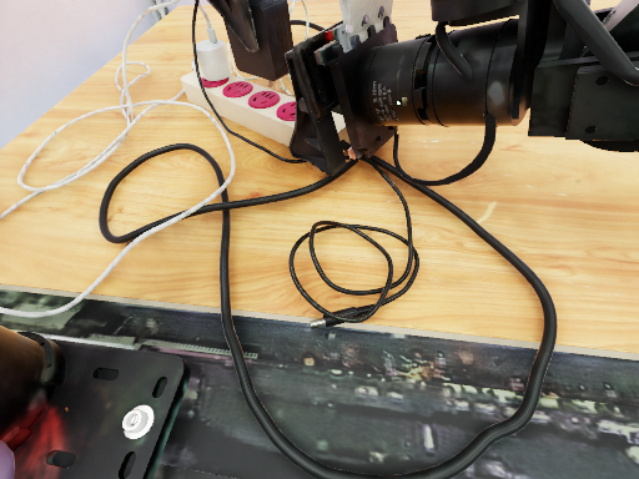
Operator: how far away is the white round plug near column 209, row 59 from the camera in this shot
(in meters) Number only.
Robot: 0.359
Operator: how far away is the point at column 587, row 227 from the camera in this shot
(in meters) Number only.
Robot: 0.248
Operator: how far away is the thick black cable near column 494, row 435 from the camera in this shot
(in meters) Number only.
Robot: 0.162
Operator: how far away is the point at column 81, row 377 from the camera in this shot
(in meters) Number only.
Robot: 0.176
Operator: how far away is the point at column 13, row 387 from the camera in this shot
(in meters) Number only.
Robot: 0.151
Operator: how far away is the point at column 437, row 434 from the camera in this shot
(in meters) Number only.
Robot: 0.168
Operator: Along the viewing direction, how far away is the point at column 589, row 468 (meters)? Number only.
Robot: 0.155
